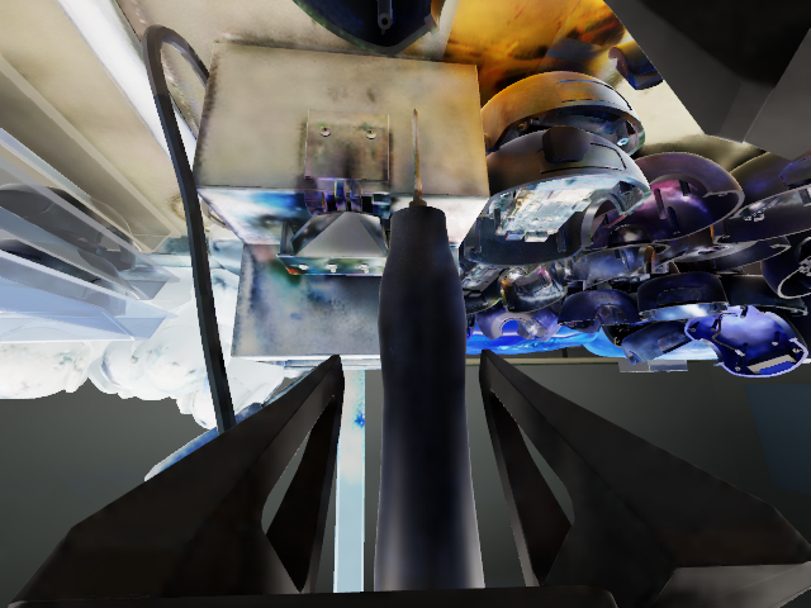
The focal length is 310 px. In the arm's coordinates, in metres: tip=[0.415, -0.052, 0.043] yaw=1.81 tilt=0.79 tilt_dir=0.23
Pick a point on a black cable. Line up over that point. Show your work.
Black cable: at (188, 193)
Where the gripper would land: (406, 218)
Gap right in the picture ≈ -0.074 m
Gap up in the picture ≈ 0.027 m
Picture right, in the arm's axes = (cos(yaw), sin(yaw)) = (cos(1.81), sin(1.81)) = (-0.237, 0.972)
Picture up, in the arm's axes = (-sin(yaw), cos(yaw)) = (-0.972, -0.237)
Move = gap right × picture right + gap up × picture up = -0.074 × (-0.237, 0.972) + 0.027 × (-0.972, -0.237) = (-0.009, -0.078) m
Goal = tip + move = (0.415, -0.052) + (-0.009, -0.078) = (0.406, -0.130) m
Length of the move = √((-0.009)² + (-0.078)²) = 0.079 m
Already lined up (within 0.02 m)? 0.079 ≥ 0.02, so no
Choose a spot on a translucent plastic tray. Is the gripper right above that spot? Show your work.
Translucent plastic tray: at (70, 312)
Where the gripper would land: (406, 218)
Gap right in the picture ≈ -0.226 m
Gap up in the picture ≈ -0.079 m
Picture right, in the arm's axes = (cos(yaw), sin(yaw)) = (cos(1.81), sin(1.81)) = (-0.237, 0.972)
Picture up, in the arm's axes = (-sin(yaw), cos(yaw)) = (-0.972, -0.237)
Move = gap right × picture right + gap up × picture up = -0.226 × (-0.237, 0.972) + (-0.079) × (-0.972, -0.237) = (0.130, -0.201) m
Goal = tip + move = (0.415, -0.052) + (0.130, -0.201) = (0.545, -0.253) m
Length of the move = √(0.130² + (-0.201)²) = 0.239 m
Lined up (within 0.02 m)? 0.239 ≥ 0.02, so no
